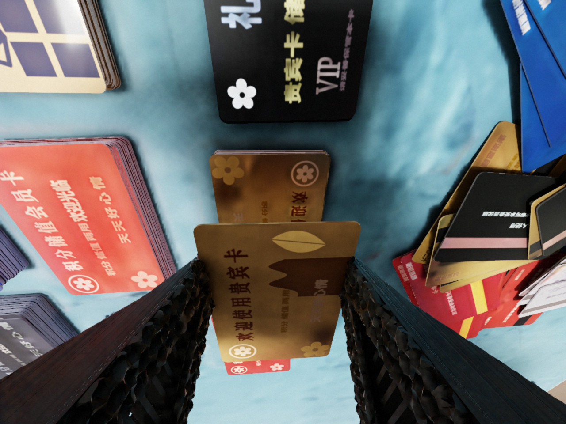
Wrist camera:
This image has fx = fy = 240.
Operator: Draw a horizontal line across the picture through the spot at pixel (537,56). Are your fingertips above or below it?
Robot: The fingertips appear below the spot at pixel (537,56) in the picture.
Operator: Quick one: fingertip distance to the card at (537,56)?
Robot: Distance is 12.7 centimeters.
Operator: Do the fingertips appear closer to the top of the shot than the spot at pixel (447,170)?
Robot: No.
